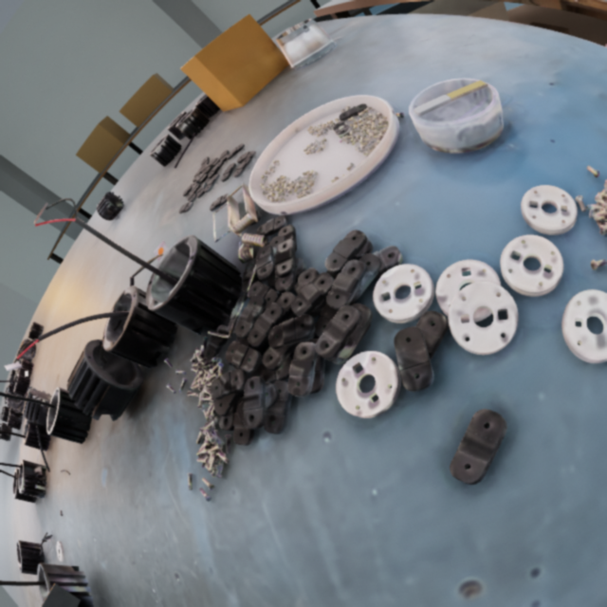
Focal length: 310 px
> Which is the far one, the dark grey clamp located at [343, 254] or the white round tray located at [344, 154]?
The white round tray.
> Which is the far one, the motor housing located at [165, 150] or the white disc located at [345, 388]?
The motor housing.
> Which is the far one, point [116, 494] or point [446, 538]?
Point [116, 494].
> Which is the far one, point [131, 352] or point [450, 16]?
Point [450, 16].
